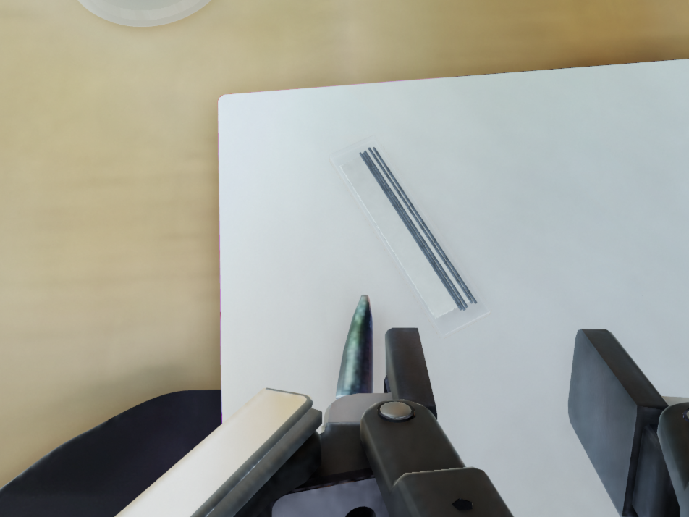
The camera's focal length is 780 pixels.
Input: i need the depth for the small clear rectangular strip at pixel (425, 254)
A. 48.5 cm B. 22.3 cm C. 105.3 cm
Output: B
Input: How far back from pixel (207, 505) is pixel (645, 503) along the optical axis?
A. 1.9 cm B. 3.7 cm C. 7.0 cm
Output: B
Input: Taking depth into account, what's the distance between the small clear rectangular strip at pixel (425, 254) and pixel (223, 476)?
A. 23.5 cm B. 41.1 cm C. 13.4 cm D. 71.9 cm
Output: C
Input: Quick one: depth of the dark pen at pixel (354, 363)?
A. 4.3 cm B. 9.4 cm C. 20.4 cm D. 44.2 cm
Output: C
